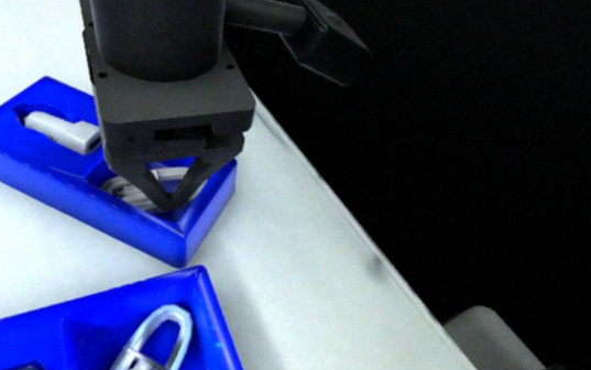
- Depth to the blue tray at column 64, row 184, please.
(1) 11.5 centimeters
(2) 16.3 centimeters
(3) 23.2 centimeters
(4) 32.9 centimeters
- (3)
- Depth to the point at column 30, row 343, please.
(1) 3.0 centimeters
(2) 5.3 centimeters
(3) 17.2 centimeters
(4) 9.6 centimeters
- (3)
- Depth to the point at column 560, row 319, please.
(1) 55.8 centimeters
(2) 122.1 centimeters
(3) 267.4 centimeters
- (2)
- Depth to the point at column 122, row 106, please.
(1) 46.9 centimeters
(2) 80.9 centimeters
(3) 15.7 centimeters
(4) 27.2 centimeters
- (3)
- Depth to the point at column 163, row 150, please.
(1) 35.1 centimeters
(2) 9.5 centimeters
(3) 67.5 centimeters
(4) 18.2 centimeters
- (4)
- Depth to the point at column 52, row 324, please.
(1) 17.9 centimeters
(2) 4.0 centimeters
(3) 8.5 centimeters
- (1)
